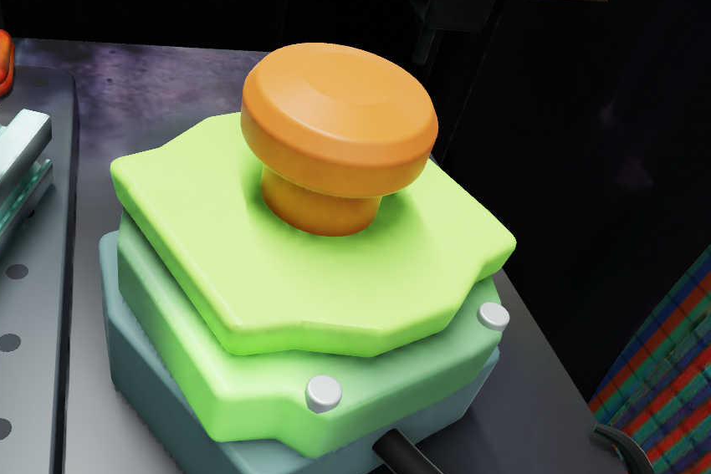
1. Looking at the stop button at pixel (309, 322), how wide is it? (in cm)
9.9
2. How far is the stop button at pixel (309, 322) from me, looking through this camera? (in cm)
12.5
